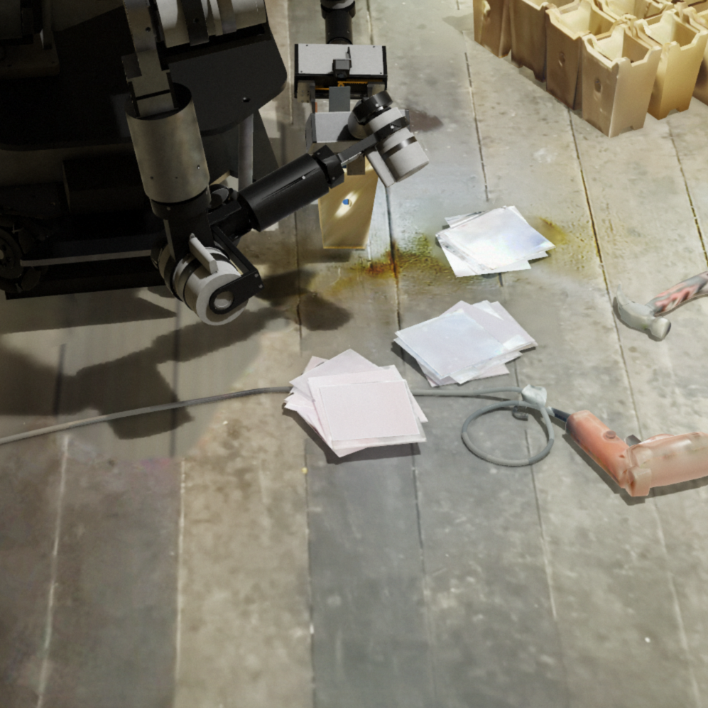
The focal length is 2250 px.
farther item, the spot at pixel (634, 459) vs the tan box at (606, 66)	The tan box at (606, 66)
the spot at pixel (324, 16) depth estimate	3.6 m
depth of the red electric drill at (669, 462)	3.0 m
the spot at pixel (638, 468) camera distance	3.0 m
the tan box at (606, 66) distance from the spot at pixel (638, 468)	0.9 m
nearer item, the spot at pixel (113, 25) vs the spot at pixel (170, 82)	The spot at pixel (170, 82)
